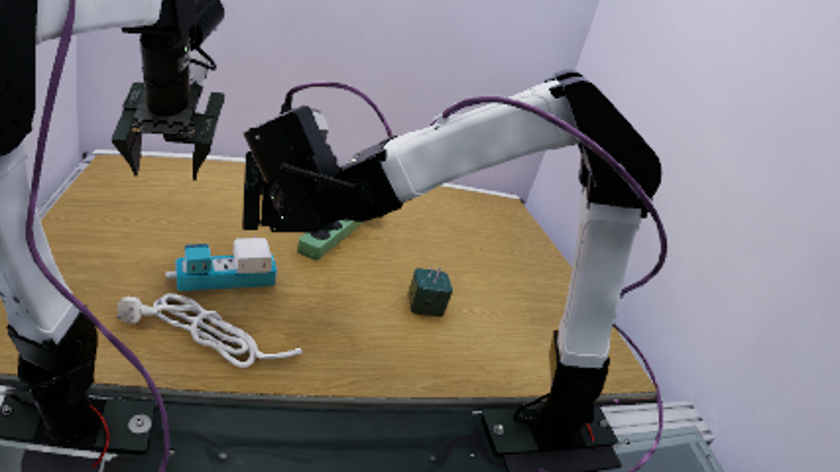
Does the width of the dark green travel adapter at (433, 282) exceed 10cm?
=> No
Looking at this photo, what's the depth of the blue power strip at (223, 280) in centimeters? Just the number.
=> 69.8
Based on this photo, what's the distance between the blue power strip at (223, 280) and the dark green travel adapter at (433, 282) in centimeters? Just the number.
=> 32.2
